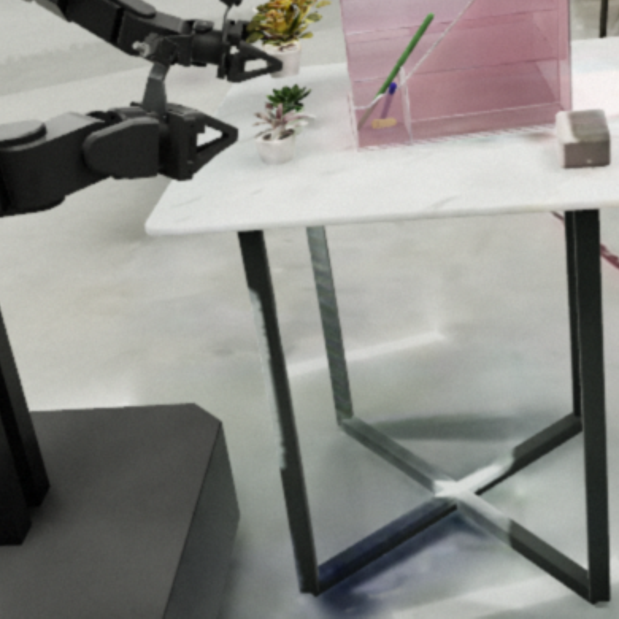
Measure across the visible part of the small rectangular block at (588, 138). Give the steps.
Real span: about 6.7 cm
Edge pixels: (557, 140), (610, 137)
Span in the image = sqrt((610 - 557)^2 + (140 - 137)^2) = 53 px
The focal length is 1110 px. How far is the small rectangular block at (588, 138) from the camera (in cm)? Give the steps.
Depth = focal length * real span / span in the image = 1110 * 6.7 / 53 = 140.3 cm
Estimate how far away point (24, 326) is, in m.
2.93
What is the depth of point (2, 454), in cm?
166.5
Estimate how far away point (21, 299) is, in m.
3.08
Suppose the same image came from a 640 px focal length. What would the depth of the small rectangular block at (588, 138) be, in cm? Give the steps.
Depth = focal length * real span / span in the image = 640 * 6.7 / 53 = 80.9 cm
